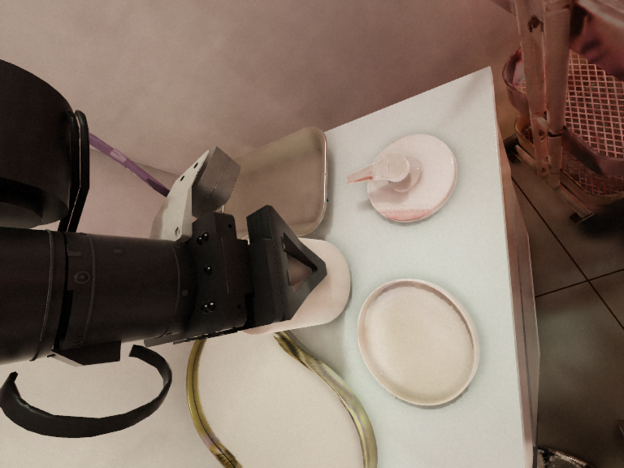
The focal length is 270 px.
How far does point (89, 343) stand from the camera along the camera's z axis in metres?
0.124

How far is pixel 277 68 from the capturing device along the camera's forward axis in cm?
48.4

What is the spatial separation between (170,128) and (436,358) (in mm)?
568

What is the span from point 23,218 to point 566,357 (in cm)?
111.8

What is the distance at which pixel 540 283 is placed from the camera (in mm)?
823

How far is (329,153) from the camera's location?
11.70 inches

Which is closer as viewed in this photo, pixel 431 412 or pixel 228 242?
pixel 228 242

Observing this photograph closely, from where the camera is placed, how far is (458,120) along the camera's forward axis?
0.216 meters

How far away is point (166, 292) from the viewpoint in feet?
0.460

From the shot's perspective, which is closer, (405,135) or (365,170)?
(365,170)

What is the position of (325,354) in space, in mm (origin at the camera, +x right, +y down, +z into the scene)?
(13, 116, 264)

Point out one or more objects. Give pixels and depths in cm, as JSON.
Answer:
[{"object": "pink trolley cart", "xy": [545, 49], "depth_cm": 32.1}]

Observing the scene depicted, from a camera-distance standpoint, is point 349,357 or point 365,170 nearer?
point 365,170

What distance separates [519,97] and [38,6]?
770 millimetres

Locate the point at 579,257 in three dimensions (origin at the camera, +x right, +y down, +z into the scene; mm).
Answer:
(761, 66, 778)

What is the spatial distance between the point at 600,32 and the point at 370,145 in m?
0.243

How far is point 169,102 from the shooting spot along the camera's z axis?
480 mm

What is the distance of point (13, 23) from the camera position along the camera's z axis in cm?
33.6
